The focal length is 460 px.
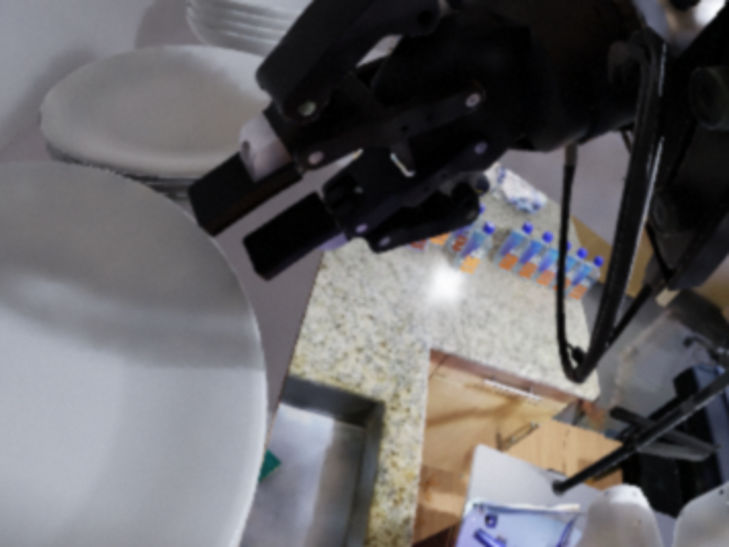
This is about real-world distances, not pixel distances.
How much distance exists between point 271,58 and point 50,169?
154 millimetres

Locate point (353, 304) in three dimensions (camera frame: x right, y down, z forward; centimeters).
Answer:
(-2.9, 7.8, 115.8)

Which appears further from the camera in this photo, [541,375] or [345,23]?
[541,375]

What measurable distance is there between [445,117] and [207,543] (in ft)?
0.511

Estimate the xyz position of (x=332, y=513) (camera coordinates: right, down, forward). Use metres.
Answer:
(-0.066, 0.532, 0.919)

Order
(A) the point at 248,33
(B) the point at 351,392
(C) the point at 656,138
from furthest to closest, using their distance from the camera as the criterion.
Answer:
1. (B) the point at 351,392
2. (A) the point at 248,33
3. (C) the point at 656,138

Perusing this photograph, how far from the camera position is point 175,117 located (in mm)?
298

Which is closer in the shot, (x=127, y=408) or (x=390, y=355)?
(x=127, y=408)

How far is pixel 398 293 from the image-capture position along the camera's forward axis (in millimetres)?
1233

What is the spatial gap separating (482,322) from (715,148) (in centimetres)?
117.2

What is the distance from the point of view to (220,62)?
366 mm

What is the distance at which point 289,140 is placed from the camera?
5.47 inches

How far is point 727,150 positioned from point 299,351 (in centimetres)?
96.0

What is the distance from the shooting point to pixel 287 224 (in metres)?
0.185

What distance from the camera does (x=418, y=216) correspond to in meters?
0.204

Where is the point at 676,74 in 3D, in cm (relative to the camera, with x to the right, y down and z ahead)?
(11.3, -7.6, 13.0)

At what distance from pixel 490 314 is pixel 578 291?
40.4 cm

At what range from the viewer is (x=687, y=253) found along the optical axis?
0.536 ft

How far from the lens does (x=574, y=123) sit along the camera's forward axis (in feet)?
0.491

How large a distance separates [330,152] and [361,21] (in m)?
0.045

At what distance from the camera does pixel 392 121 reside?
140mm

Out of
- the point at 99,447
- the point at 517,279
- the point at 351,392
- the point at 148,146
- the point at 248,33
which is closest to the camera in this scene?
the point at 99,447

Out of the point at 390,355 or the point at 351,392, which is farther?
the point at 390,355
